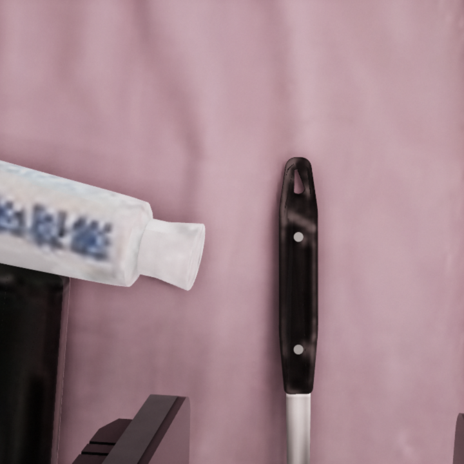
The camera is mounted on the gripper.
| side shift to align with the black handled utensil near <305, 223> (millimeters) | left: 11 |
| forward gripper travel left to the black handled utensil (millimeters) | 188 |
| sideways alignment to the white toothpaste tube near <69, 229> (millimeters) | left: 101 |
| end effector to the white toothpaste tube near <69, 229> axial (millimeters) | 169 |
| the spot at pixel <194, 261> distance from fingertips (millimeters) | 186 |
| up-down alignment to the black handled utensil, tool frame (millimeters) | up: 16 |
